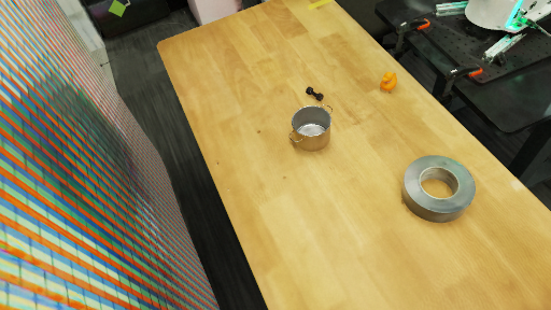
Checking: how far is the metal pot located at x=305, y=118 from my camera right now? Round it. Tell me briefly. Depth: 97 cm.
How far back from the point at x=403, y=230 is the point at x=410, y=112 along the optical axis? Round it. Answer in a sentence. It's 18 cm deeper.
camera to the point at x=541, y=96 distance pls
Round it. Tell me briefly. Roughly 95 cm from the viewpoint.
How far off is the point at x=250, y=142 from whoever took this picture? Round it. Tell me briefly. Roughly 98 cm.
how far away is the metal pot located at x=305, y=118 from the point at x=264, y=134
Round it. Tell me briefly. approx 11 cm
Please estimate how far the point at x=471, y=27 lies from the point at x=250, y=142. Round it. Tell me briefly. About 72 cm, straight-line.
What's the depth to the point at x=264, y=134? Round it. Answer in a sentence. The depth is 99 cm.
